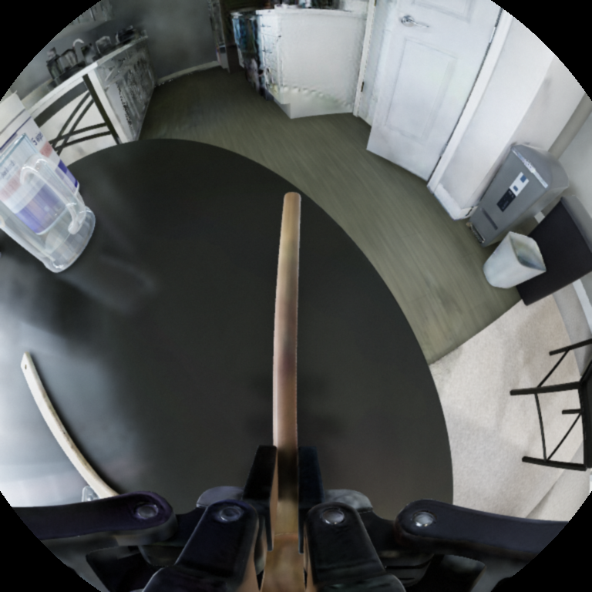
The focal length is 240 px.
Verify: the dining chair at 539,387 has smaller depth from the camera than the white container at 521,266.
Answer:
Yes
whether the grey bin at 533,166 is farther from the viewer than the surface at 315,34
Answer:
No
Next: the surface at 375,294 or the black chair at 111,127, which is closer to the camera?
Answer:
surface at 375,294
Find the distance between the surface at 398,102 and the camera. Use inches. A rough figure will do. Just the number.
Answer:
37
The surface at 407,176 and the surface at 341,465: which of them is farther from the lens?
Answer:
surface at 407,176
